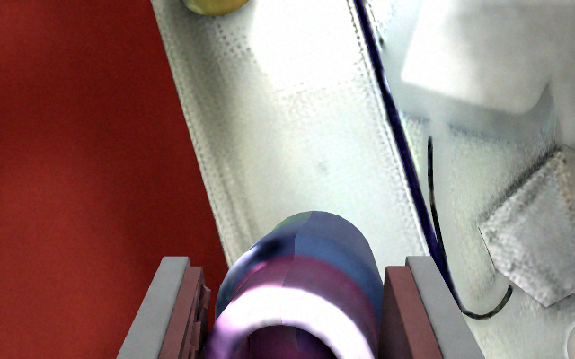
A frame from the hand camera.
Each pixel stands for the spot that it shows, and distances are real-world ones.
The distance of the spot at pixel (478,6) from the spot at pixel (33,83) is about 0.632 m.
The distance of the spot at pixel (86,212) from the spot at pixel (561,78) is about 0.610 m.
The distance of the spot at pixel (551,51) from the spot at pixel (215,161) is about 0.177 m.
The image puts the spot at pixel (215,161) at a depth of 0.286 m.
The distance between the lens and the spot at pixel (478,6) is 0.272 m.
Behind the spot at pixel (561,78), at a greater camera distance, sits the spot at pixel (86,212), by 0.451 m.
